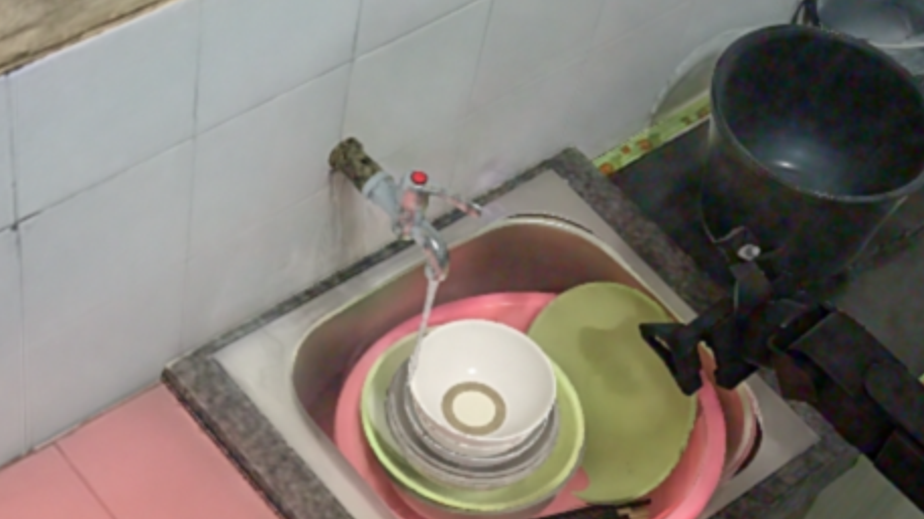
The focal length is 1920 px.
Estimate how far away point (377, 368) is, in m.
1.77
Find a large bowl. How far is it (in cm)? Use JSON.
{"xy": [449, 517], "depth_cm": 172.1}
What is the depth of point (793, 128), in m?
1.99
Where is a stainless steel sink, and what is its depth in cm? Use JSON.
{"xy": [302, 376], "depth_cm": 176.0}
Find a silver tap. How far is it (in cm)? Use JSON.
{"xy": [385, 194], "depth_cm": 158.2}
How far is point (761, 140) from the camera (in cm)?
199.5
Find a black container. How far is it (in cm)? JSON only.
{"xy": [785, 93], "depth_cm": 195.9}
